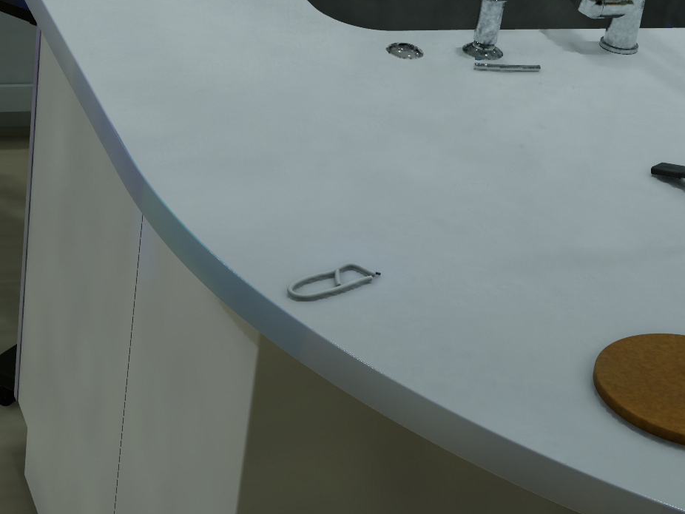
> How far off is point x=243, y=78 from whoever took this picture? In m, please. Number only.
2.09
> How far off is the flanged chrome cylinder @ x=489, y=1 from whoever took this picture? In m, please. Number only.
2.21
> How far off is point x=112, y=436 from whoever took this picture? In m, please. Number only.
2.36
